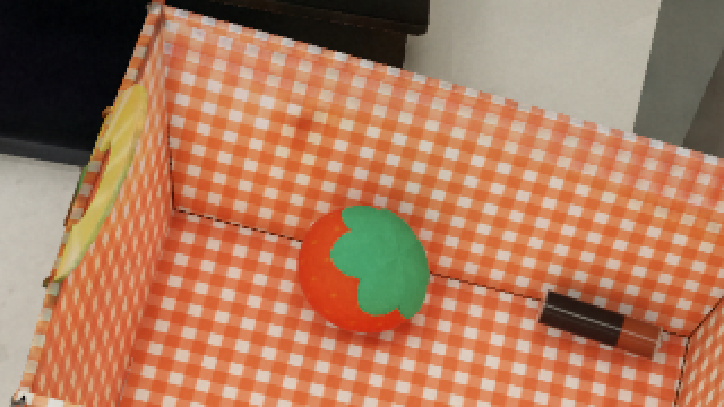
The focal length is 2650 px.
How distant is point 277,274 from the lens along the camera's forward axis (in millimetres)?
1060

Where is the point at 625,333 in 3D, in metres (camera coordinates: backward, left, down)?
(-1.054, -0.104, 0.052)

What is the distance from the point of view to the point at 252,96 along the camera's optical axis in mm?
1022

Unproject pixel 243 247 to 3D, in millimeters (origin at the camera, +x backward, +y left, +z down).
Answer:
(-1065, 48, 18)

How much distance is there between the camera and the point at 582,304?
1.058 m

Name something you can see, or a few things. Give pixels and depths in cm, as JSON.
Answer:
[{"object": "strawberry", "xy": [374, 267], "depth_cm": 101.4}, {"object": "battery", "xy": [598, 328], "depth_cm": 105.5}]

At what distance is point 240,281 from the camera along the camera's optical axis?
1.056 m

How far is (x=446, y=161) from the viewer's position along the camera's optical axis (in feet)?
3.372

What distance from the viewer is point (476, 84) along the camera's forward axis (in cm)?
113.0

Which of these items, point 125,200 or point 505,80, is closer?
point 125,200

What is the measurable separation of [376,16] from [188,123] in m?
0.089

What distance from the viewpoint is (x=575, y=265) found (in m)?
1.055

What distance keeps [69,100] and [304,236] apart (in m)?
0.111

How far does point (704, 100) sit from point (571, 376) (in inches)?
17.04

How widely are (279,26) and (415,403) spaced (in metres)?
0.178

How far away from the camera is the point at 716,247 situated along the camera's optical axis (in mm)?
1035
